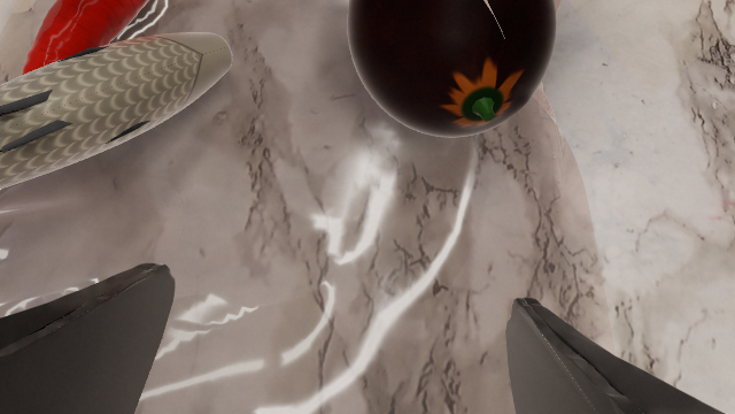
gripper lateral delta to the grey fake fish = left 0.077 m
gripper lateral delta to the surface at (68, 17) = left 0.118 m
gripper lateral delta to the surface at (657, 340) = right 0.110 m
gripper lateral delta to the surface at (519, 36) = right 0.051 m
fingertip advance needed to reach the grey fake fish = 0.064 m
